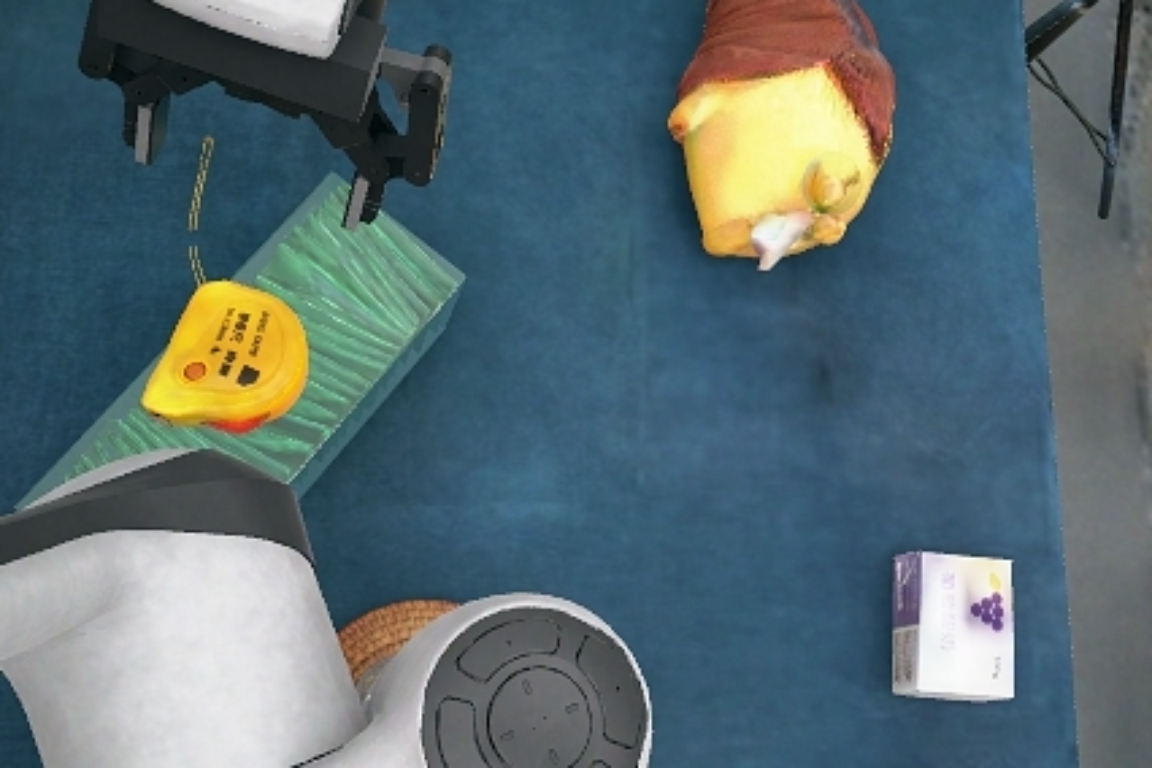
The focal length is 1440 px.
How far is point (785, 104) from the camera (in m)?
0.885
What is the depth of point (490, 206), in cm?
91.2
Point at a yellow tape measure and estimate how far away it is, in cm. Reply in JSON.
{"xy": [244, 366], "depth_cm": 71.1}
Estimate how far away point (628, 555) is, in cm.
87.8
